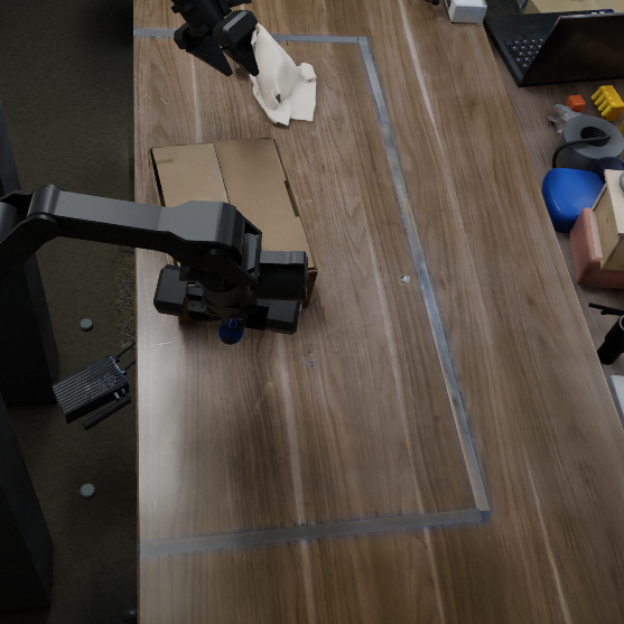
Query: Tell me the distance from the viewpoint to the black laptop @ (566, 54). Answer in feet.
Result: 6.1 ft.
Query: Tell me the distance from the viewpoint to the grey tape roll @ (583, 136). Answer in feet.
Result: 6.0 ft.
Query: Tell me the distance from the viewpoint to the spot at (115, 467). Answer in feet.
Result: 7.2 ft.
